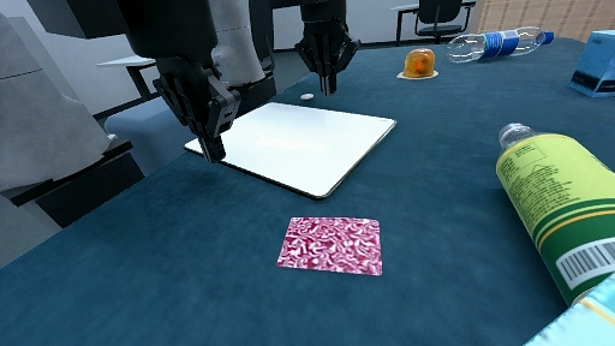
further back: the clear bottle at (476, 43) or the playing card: The clear bottle.
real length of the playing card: 85 millimetres.
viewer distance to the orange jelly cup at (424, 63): 549 millimetres.
